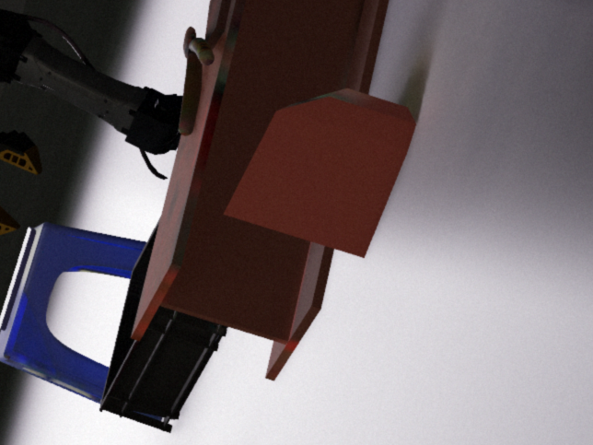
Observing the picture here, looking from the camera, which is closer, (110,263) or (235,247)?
(235,247)

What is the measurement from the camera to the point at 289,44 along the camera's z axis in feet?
14.818

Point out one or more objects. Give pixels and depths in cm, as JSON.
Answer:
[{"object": "blue stool", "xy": [75, 250], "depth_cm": 539.0}]

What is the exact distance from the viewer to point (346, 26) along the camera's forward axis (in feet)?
14.930

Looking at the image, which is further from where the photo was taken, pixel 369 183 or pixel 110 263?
pixel 110 263

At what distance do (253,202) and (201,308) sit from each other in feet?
1.076

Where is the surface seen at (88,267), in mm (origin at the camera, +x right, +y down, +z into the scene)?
(-322, 70, 5621)

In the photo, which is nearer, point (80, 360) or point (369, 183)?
point (369, 183)

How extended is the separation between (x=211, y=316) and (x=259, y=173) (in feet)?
1.177

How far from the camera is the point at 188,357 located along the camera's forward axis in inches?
199.74

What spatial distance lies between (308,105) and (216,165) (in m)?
0.457

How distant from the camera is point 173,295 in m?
4.319

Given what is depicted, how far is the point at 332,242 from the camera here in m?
4.048

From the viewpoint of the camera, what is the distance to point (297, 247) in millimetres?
4393

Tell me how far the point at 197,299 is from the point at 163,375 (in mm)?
815

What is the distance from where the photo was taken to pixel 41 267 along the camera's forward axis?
5.383 m

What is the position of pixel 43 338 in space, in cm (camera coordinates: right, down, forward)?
(-37.5, 17.2, 537.7)

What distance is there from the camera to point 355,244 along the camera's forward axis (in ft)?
13.283
